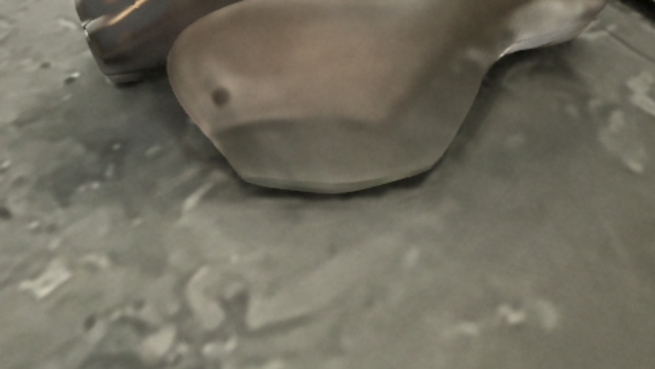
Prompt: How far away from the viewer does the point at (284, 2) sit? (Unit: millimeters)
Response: 209 mm

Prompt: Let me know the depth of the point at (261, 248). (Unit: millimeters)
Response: 202 mm

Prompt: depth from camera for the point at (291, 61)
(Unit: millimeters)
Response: 204 mm

